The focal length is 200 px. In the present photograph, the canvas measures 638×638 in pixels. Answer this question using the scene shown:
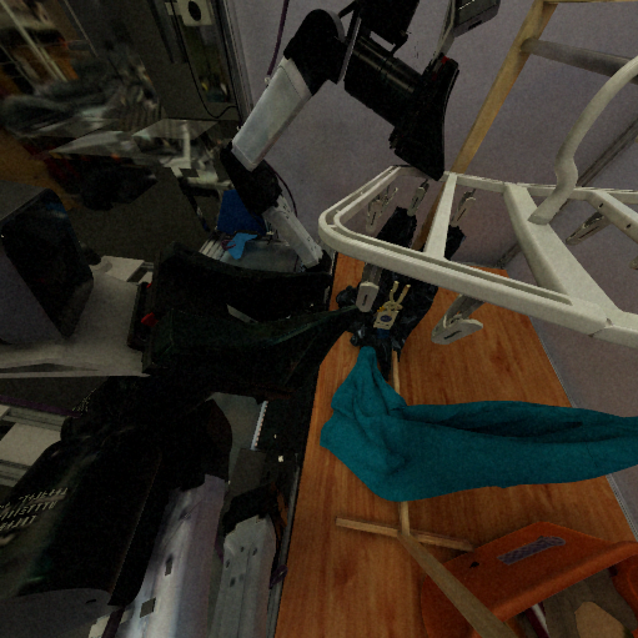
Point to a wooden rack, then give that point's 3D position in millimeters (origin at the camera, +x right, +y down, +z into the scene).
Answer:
(500,88), at (258, -329, 279)

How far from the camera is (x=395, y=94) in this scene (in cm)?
27.8

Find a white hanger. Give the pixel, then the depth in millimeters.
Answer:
[566,306], 106 millimeters

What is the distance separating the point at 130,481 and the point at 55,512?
0.025m

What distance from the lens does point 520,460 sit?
21.8cm

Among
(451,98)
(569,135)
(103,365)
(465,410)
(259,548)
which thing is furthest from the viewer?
(451,98)

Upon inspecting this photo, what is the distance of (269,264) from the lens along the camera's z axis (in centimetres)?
83.2

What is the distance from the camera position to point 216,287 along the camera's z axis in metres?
0.140

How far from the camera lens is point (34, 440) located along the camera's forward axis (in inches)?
19.05

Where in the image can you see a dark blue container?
(229, 214)

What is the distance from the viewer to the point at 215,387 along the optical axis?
116 millimetres

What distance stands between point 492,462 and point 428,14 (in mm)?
851

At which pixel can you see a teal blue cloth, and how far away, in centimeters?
(562, 436), 20.2 centimeters

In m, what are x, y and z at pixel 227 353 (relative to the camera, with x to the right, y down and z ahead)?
(-0.042, 0.016, 0.090)

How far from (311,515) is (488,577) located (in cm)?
31.0

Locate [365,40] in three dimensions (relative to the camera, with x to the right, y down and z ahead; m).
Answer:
(0.064, -0.382, 0.269)

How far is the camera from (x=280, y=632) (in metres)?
0.341

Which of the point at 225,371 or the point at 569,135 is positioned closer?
the point at 225,371

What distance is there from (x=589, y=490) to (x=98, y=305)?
35.13 inches

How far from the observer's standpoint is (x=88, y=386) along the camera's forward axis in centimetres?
83.6

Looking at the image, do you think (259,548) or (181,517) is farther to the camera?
(259,548)
